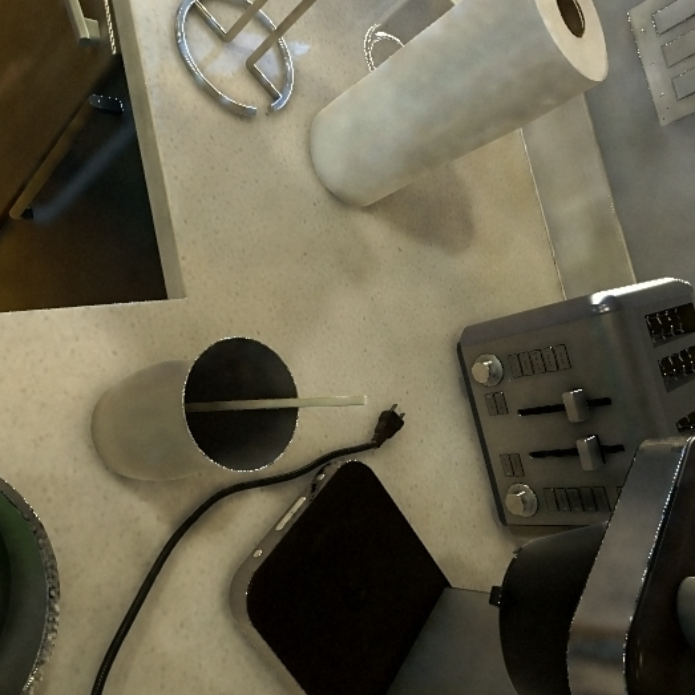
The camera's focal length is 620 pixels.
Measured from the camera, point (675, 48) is 81 cm away.
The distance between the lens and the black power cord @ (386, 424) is 64 cm.
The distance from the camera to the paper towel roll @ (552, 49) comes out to 47 cm.
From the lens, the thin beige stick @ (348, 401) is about 38 cm away.
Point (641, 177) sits 87 cm from the camera.
